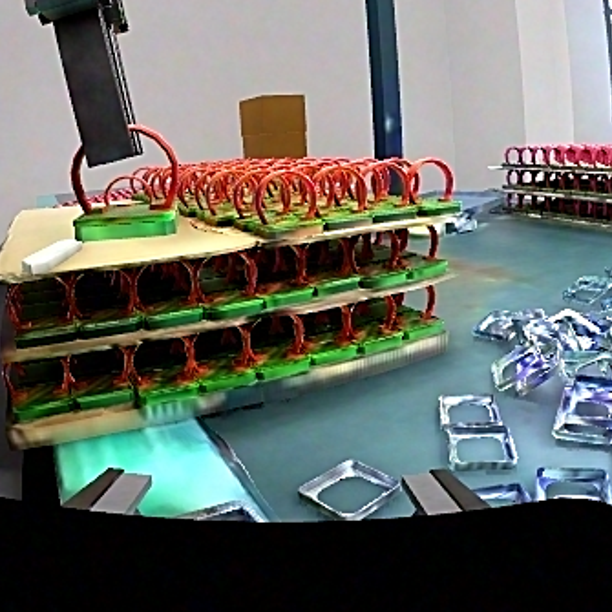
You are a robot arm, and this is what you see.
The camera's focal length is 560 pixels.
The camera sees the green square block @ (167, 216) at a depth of 22.9 cm.
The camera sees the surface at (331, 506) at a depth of 29.9 cm.
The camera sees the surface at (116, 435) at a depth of 37.4 cm.
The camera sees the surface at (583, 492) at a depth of 28.0 cm.
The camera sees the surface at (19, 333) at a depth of 35.0 cm.
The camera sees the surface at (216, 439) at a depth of 37.1 cm.
